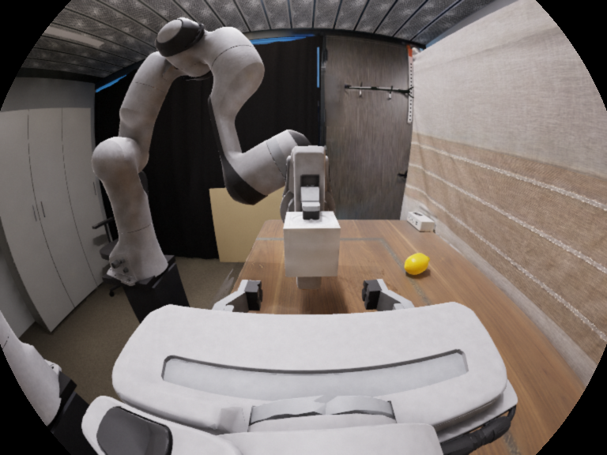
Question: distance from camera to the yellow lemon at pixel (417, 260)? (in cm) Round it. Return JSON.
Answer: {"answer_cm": 54}

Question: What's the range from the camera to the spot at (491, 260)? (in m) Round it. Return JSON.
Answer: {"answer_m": 0.50}

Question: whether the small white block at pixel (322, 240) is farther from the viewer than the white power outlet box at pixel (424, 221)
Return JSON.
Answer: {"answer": false}

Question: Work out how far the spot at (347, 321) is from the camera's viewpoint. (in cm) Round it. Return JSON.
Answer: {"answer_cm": 11}

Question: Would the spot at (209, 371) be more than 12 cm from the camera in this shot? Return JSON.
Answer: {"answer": false}

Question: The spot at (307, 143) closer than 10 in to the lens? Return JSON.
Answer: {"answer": false}

